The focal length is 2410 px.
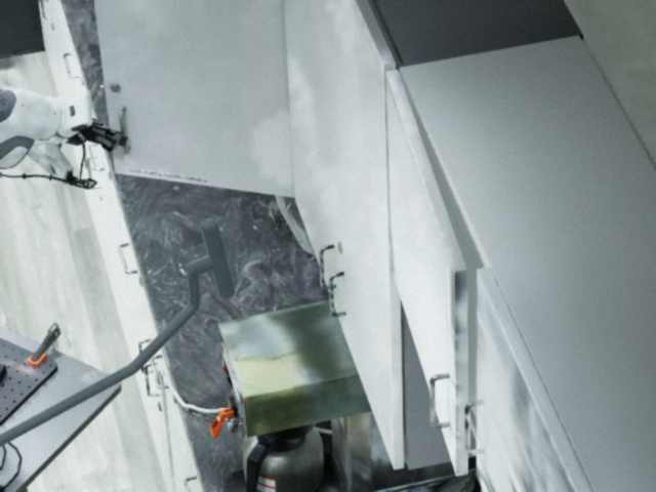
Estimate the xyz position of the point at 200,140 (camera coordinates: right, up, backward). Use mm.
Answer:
(-258, 213, -4879)

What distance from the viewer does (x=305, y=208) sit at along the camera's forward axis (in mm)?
4786

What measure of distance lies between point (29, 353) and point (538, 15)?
179.5 centimetres

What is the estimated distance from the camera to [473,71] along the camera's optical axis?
3.725 meters

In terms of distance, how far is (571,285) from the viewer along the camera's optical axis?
3.346m

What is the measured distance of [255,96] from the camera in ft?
15.637

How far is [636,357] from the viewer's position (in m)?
3.234

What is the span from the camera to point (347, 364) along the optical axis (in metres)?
4.569

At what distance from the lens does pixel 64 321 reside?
6.563 meters

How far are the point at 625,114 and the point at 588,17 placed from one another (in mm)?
188

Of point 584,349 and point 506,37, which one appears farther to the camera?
point 506,37

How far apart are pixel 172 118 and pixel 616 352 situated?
5.923ft

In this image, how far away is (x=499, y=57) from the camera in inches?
147.56

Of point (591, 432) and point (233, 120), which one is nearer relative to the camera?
point (591, 432)

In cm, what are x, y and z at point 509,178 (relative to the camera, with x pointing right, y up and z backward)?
(26.6, 9.8, -352.6)

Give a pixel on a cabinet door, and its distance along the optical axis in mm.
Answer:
(312, 112), 4491 mm

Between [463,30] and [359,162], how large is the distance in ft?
1.266

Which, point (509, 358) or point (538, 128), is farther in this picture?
point (538, 128)
